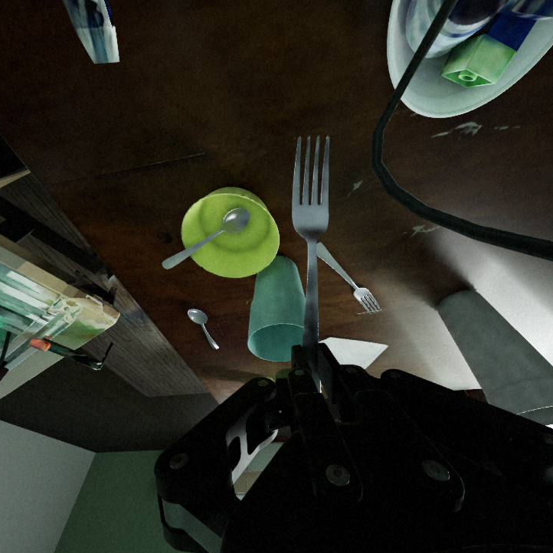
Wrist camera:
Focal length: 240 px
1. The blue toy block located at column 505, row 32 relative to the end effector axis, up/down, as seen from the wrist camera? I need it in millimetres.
226 millimeters up
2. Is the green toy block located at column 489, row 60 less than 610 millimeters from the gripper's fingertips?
yes
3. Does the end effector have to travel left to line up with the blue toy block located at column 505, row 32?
no
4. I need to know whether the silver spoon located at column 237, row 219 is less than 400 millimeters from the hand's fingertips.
yes
